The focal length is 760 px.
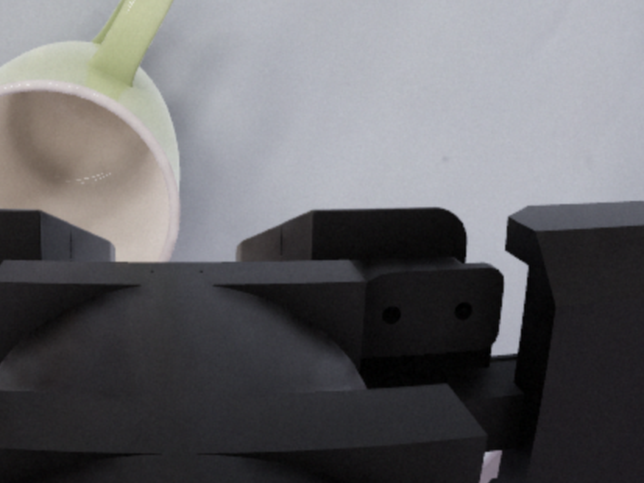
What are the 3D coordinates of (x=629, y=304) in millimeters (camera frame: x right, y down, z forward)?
(48, 11, 112)

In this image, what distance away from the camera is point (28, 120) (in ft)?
0.964

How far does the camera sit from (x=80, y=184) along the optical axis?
0.308m

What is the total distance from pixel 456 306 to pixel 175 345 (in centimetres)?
5.8

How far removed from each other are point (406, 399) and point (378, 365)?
0.062 m

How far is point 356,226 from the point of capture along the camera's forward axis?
5.24 inches

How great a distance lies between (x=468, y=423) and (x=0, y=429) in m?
0.037

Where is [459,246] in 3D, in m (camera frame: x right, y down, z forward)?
(0.025, 0.001, 0.138)

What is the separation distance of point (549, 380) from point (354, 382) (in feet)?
0.130

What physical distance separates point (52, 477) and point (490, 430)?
3.28 inches

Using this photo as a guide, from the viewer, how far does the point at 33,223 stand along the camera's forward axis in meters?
0.122

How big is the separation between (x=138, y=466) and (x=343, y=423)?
17 mm

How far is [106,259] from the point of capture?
17.7cm

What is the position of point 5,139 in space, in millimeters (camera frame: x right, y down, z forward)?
(-128, -40, 287)

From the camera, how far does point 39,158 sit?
0.989 ft

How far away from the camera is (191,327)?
0.080m

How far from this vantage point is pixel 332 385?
0.079m

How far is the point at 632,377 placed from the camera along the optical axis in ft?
0.380
